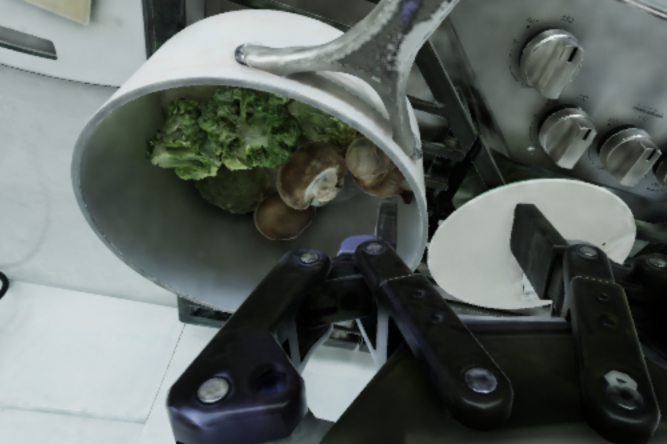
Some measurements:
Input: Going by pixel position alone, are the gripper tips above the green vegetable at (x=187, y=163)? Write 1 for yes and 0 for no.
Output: 0.
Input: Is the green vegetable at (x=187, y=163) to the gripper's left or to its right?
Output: It's left for the green vegetable at (x=187, y=163).
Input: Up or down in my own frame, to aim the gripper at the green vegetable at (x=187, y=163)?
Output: In the gripper's own frame, the vertical direction toward the green vegetable at (x=187, y=163) is down.
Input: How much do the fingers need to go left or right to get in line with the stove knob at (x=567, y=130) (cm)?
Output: Maybe 11.9 cm to the right.
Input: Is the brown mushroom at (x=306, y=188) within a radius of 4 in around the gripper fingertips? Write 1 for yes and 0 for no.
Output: 0
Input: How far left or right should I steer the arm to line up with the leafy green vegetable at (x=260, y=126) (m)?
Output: I'd say 0.111 m to the left.
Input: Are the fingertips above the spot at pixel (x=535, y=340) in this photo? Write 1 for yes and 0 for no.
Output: 1.
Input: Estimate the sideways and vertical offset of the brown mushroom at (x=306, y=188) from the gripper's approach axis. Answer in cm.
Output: You'd move 8.4 cm to the left and 3.5 cm down.
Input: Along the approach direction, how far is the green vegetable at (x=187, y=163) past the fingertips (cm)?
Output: 11.7 cm.
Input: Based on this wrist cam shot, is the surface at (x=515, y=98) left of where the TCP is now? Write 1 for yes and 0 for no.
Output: 0
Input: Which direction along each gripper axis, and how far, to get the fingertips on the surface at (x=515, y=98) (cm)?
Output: In the gripper's own frame, the offset from the fingertips to the surface at (x=515, y=98) is 8.1 cm to the right, 1.5 cm up and 19.1 cm forward.
